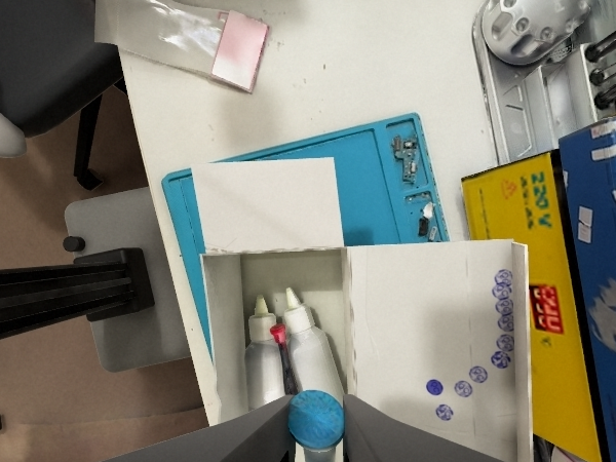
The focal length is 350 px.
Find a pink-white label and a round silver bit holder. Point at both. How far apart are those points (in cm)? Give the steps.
Pink-white label: pixel (242, 61), depth ~ 30.1 cm
Round silver bit holder: pixel (531, 10), depth ~ 26.1 cm
Offset across the image ~ 22.7 cm
Depth offset = 30.1 - 26.1 = 4.0 cm
Total distance = sqrt(offset across the image**2 + depth offset**2) = sqrt(22.7**2 + 4.0**2) = 23.0 cm
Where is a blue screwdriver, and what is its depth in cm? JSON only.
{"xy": [324, 420], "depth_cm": 7.6}
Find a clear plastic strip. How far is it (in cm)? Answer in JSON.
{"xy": [192, 36], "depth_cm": 30.0}
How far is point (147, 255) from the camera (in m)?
0.906
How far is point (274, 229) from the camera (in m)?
0.210
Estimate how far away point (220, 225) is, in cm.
20.8
